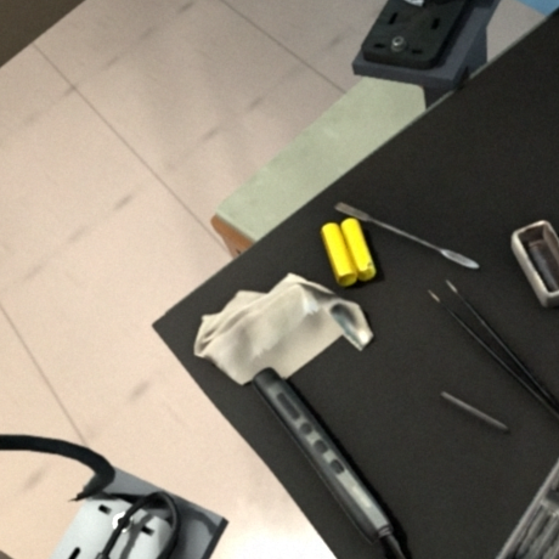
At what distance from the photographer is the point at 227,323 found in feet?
1.69

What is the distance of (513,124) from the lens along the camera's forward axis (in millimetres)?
574

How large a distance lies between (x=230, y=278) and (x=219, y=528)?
19.9 centimetres

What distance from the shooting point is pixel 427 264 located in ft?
1.71

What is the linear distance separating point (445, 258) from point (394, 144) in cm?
12.5

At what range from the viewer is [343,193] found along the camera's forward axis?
58.1cm

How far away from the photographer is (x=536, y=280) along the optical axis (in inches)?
18.61

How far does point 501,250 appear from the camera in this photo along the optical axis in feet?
1.68

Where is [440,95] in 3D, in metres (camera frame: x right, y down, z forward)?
(0.168, -0.187, 0.747)

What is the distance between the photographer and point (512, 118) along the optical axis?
578mm

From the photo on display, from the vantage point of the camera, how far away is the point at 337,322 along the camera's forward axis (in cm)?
51.0

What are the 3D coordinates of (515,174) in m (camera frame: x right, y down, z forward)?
(0.182, -0.079, 0.546)
